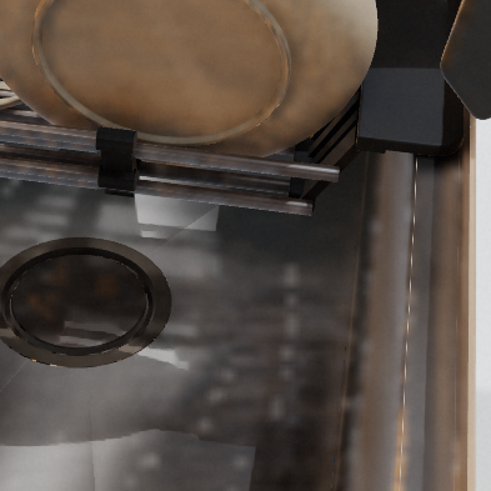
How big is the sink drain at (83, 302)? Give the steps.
Actual span ~ 8.1 cm
Edges: (11, 302), (145, 302)
Span in the image = 145 - 11 = 134 px
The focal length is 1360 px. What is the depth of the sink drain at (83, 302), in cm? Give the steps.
Distance from the camera = focal length * actual span / span in the image = 1360 * 8.1 / 134 = 82.2 cm
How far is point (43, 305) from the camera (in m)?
0.82
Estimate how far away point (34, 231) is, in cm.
86.9
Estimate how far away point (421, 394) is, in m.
0.52
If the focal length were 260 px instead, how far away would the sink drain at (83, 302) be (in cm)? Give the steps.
Distance from the camera = focal length * actual span / span in the image = 260 * 8.1 / 134 = 15.7 cm
